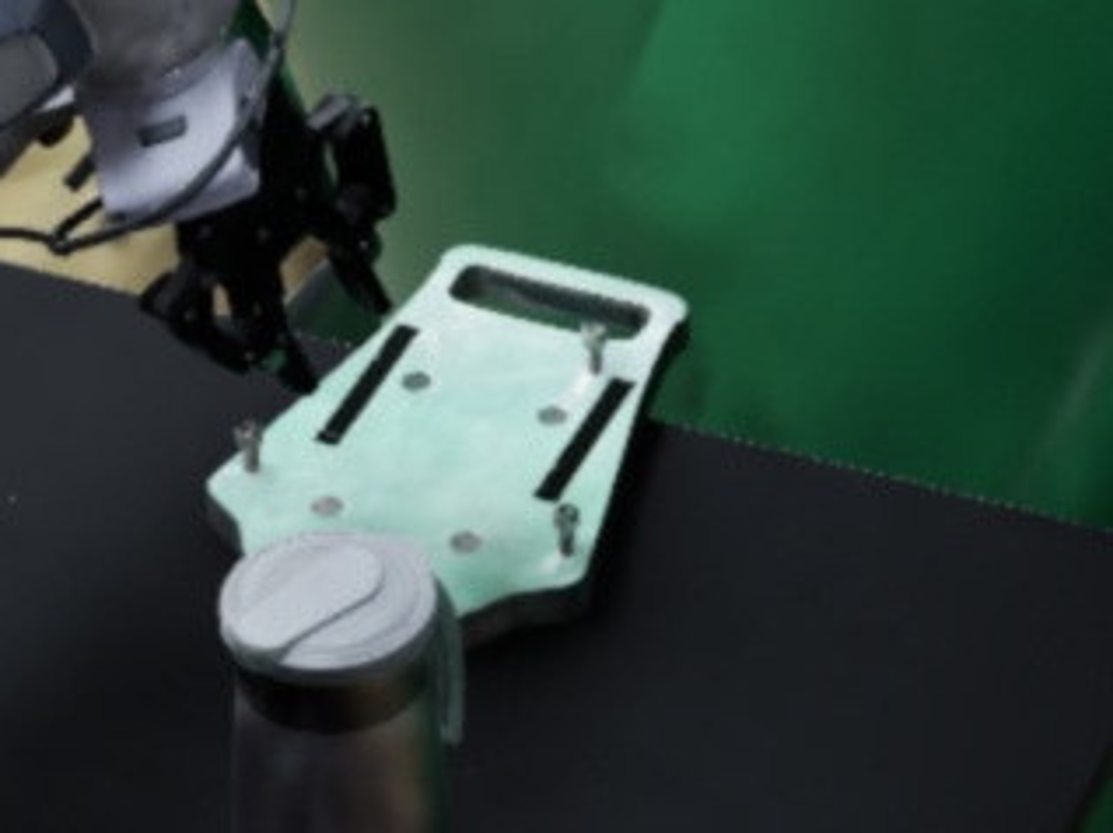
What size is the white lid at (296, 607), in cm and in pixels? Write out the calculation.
True span ~ 8.7 cm
Edge pixels: (221, 607), (437, 607)
Span in the image = 437 - 221 = 216 px
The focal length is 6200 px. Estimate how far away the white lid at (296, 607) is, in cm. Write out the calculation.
Depth = focal length * true span / span in the image = 6200 * 8.7 / 216 = 249.7 cm
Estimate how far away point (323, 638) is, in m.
2.459
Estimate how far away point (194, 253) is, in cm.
269.0
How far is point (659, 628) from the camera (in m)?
2.814
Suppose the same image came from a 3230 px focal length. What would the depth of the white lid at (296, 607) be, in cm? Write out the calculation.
Depth = focal length * true span / span in the image = 3230 * 8.7 / 216 = 130.1 cm
